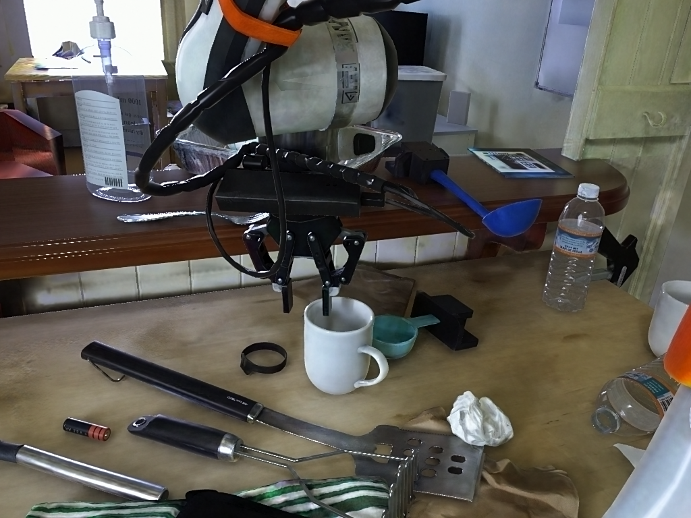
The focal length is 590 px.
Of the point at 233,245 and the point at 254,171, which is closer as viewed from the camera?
the point at 254,171

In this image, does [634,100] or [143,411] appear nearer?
[143,411]

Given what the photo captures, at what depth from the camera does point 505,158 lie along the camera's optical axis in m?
1.106

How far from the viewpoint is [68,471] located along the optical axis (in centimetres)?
55.7

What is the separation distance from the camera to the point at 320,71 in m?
0.454

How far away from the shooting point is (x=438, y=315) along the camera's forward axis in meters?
0.820

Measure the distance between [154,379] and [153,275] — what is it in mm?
295

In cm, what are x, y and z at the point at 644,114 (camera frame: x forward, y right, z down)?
(112.7, 57.2, -27.6)

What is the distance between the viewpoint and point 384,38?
1.559 ft

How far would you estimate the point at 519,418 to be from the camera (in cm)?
68.9

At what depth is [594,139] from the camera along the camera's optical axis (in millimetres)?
1133

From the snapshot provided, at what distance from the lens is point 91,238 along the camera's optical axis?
70.7 centimetres

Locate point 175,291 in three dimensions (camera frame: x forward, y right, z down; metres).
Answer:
(0.961, -0.278, 0.052)

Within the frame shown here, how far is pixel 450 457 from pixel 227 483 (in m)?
0.226

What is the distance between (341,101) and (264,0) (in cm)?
12.5

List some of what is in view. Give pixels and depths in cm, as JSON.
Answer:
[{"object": "slotted metal spatula", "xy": [218, 401], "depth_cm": 66.1}, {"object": "white crumpled paper towel", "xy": [463, 421], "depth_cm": 60.9}, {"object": "plastic water bottle", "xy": [578, 260], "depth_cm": 87.2}, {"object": "potato masher", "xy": [148, 426], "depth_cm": 61.7}, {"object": "clear pump bottle", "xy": [113, 129], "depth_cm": 76.6}, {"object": "white mug", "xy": [327, 364], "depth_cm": 67.6}]

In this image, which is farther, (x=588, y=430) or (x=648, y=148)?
(x=648, y=148)

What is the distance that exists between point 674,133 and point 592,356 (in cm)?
61.3
